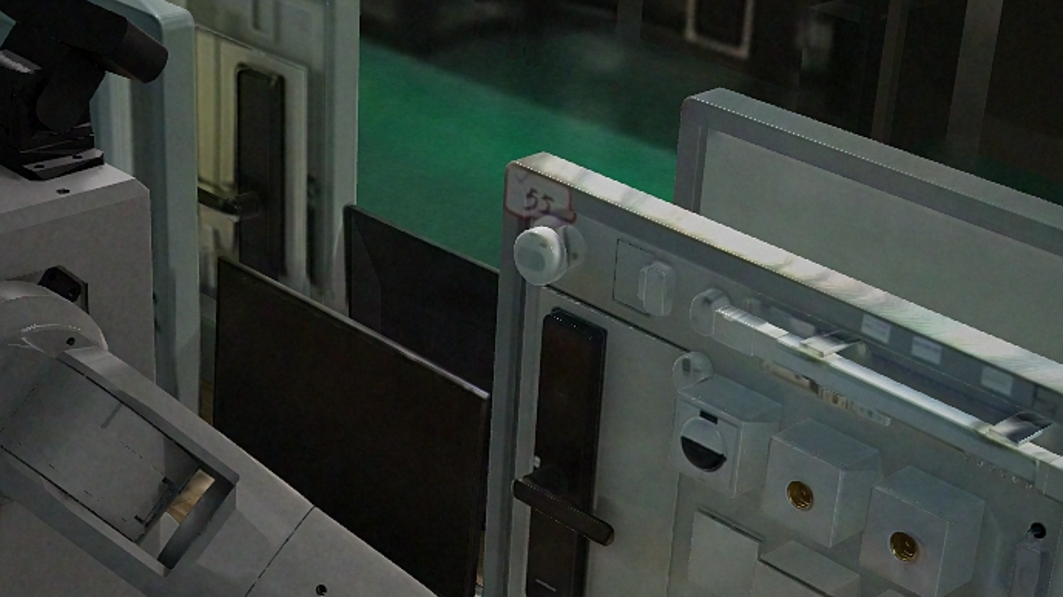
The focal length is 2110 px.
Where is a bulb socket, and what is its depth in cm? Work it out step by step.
Pixel: (900, 534)
Edge pixels: (867, 507), (974, 558)
Apparent span = sqrt((974 - 867)^2 + (558 - 507)^2) = 119 px
Physical span: about 10.9 cm
Depth = focal length * physical span / apparent span = 2110 * 10.9 / 119 = 193.3 cm
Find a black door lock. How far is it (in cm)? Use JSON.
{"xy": [559, 540], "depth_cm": 234.8}
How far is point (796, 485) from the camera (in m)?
2.029
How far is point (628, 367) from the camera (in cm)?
221.4
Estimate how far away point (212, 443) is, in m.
1.371
